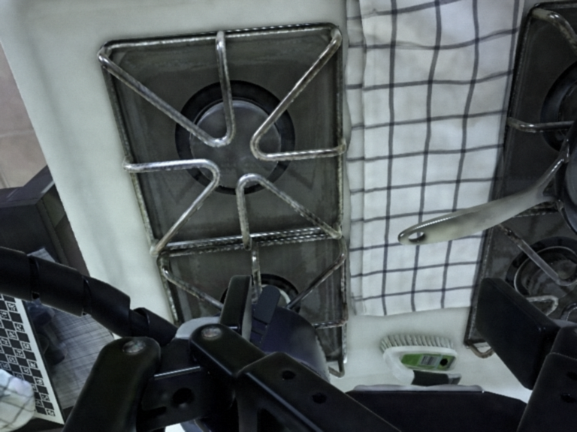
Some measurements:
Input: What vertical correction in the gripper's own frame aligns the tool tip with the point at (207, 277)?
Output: Down: 14.5 cm.
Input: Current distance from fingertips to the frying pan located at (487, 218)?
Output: 23.8 cm.
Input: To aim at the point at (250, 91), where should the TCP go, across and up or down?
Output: Left: 6.0 cm and up: 7.7 cm.
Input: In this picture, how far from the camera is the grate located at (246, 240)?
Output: 43.4 cm.
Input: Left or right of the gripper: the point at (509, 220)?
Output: Right.
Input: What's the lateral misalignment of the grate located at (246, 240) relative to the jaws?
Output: Left: 6.6 cm.
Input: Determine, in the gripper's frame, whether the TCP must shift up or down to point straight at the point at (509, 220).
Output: Down.
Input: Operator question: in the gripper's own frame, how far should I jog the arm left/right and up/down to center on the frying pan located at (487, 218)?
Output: Right: 14.7 cm and down: 2.8 cm.
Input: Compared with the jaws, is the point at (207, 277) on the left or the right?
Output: Left.
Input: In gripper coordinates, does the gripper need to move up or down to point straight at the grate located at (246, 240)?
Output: Down.
